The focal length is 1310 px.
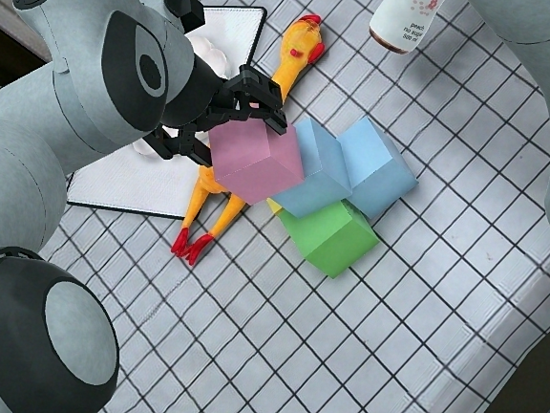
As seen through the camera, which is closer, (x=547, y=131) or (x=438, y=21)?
(x=547, y=131)

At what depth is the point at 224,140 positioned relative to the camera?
1.40 meters

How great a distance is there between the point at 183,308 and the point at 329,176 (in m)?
0.30

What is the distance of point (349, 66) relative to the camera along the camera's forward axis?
1.63 metres

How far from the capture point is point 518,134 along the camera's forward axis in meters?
1.47

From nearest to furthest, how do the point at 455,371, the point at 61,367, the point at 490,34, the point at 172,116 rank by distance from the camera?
the point at 61,367 < the point at 172,116 < the point at 455,371 < the point at 490,34

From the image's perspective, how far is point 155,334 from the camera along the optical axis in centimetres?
162.4

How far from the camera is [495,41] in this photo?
1.53 m

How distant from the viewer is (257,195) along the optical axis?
1.43m

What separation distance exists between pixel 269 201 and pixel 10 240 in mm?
673

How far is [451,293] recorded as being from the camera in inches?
56.34

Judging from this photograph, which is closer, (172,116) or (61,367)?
(61,367)

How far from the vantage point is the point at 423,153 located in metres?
1.52

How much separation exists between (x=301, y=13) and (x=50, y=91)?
636 mm

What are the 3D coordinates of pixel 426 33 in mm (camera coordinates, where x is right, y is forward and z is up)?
(183, 1584, 208)

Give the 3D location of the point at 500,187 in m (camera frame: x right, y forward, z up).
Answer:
(0.250, 1.452, 0.021)

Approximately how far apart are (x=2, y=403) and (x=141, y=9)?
20.73 inches

